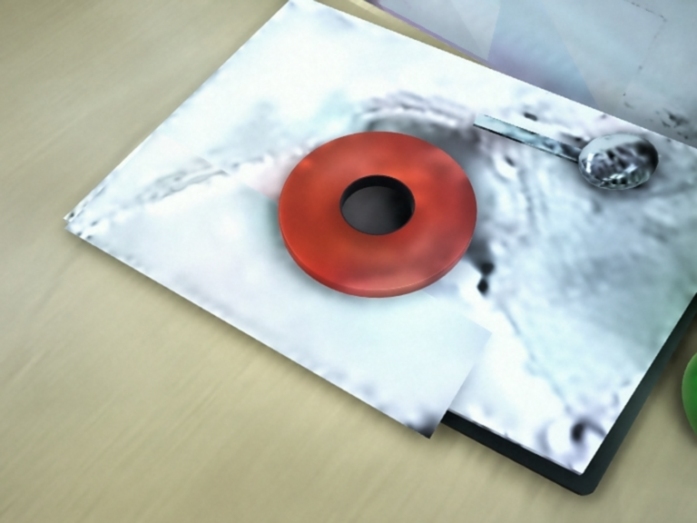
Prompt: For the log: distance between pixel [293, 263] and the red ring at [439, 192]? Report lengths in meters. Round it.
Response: 0.08 metres

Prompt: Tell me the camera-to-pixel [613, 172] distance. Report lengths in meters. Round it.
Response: 0.31 metres

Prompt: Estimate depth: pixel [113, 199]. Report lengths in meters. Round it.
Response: 0.32 metres

